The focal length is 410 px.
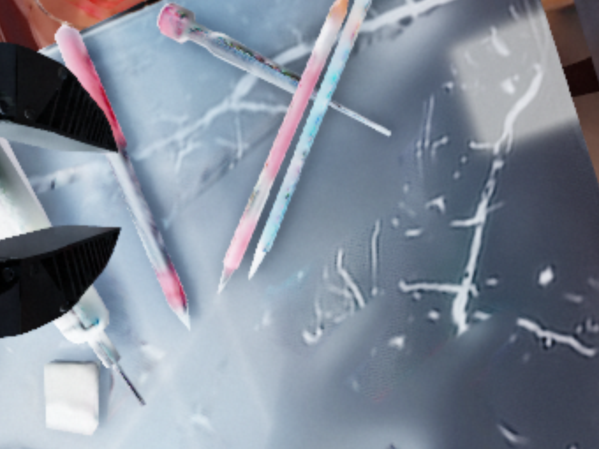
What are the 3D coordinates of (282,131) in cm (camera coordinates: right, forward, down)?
(-1.0, 19.5, -4.6)

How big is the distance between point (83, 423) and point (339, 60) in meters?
0.244

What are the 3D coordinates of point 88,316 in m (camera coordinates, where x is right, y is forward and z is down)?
(-0.113, 0.209, 0.047)

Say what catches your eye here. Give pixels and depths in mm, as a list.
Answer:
- screwdriver (228, 50): 190 mm
- small off-white block (76, 405): 231 mm

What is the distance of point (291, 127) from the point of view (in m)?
0.195

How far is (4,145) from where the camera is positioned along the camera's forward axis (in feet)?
0.674

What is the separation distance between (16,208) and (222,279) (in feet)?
0.366

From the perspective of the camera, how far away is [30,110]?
0.110m

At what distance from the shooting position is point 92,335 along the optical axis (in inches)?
8.30

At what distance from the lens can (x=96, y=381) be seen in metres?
0.231

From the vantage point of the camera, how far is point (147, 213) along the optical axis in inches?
8.24

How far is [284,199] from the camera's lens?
202 millimetres

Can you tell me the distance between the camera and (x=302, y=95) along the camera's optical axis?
19.0 centimetres
